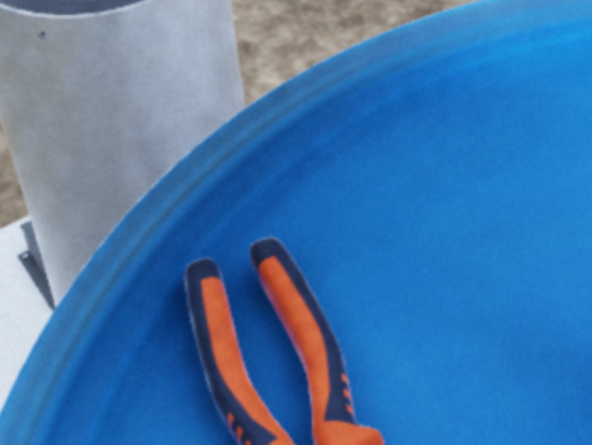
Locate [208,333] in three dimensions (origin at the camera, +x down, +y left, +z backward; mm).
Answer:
(40, 32, -480)

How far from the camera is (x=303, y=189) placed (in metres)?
0.570

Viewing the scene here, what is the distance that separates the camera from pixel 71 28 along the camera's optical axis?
29.97 inches

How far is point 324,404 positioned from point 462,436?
0.165 feet

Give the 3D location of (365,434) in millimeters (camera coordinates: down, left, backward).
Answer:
(70, -23, -433)

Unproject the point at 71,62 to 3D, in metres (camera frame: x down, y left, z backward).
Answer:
(-0.093, 0.130, -0.781)

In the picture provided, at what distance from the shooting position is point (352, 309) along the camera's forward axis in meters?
0.503

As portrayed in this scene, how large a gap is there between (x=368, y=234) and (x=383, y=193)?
0.091 feet

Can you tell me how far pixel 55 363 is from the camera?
0.488 m

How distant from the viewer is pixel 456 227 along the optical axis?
532 millimetres

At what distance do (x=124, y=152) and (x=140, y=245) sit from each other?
0.316 meters

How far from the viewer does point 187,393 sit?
487 mm

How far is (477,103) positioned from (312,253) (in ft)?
0.415

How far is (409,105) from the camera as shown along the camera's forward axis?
611 mm

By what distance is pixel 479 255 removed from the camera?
51.7 cm

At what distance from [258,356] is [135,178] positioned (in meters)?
0.384

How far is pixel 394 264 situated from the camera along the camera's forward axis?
1.704 feet
